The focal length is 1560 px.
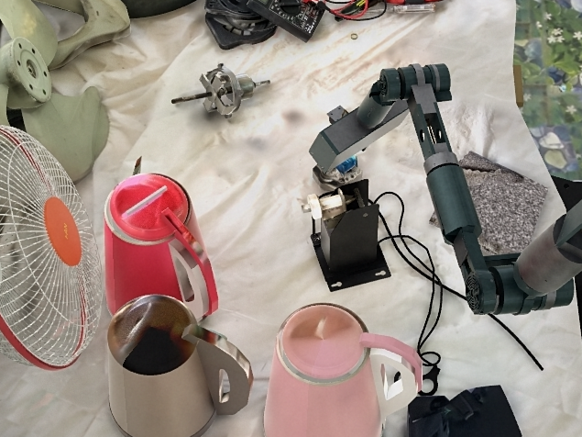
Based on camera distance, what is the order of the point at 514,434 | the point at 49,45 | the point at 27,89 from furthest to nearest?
the point at 49,45, the point at 27,89, the point at 514,434

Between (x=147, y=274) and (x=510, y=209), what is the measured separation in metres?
0.601

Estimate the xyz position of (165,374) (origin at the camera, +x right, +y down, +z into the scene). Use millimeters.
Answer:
(-168, 208, 2092)

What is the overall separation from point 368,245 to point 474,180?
0.753ft

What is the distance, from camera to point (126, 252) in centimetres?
218.7

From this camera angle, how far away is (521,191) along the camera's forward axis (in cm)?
246.8

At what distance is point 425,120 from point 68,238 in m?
0.531

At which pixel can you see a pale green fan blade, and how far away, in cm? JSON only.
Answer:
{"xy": [27, 85], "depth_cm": 241.4}

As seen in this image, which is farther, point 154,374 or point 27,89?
point 27,89

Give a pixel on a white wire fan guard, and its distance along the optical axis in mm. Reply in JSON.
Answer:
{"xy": [66, 252], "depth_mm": 2196}

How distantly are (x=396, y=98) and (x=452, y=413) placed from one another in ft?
1.478

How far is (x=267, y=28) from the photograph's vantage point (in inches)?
104.52

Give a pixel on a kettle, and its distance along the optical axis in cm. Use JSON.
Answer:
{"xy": [148, 350], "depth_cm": 209.3}

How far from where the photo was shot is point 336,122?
2301 millimetres

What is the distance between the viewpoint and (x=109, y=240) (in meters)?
2.206

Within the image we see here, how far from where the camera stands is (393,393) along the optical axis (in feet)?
7.048

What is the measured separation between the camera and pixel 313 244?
2.426m

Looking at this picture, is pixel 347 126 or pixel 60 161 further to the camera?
pixel 60 161

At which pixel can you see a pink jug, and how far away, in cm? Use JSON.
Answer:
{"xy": [317, 415], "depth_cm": 208.9}

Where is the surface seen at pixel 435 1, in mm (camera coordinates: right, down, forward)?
(250, -374, 2690)

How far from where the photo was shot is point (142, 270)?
221.0cm
